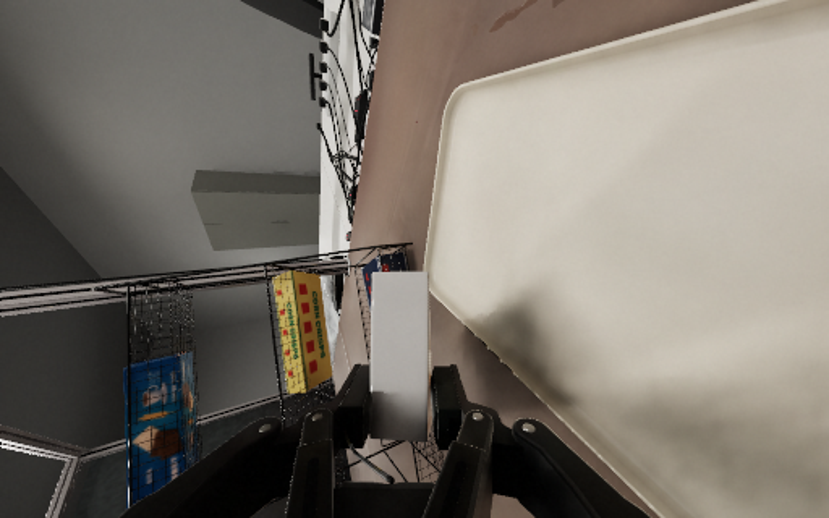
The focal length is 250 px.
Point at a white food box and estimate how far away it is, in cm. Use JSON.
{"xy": [392, 339], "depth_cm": 14.5}
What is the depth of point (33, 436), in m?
0.972
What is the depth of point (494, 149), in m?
0.256
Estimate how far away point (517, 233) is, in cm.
24.1
